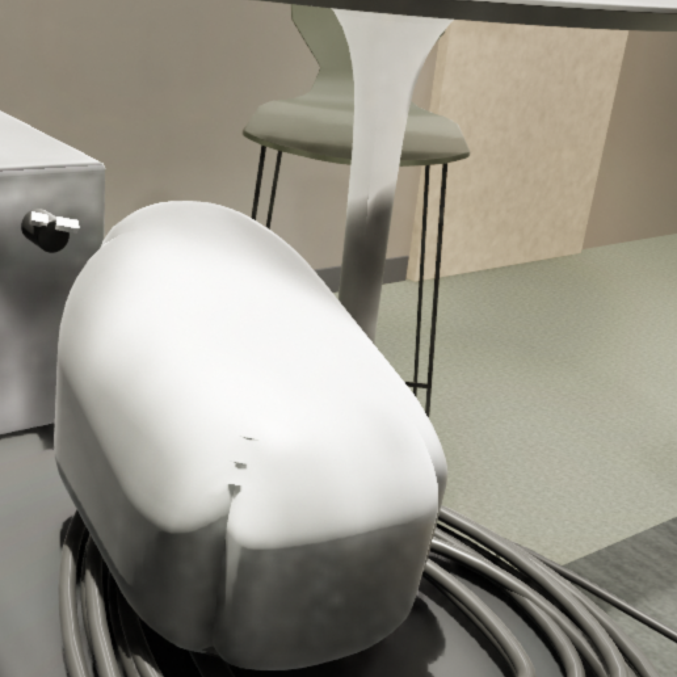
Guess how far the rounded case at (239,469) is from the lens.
roughly 270 millimeters
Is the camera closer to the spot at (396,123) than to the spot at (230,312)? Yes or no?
no
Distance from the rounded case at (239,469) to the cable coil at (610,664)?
roughly 141 millimeters
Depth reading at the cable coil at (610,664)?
roughly 317 millimeters
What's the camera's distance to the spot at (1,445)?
roughly 427 millimeters
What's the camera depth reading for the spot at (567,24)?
roughly 998 millimeters
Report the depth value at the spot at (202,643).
roughly 290 millimeters
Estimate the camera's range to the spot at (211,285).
roughly 321 millimeters
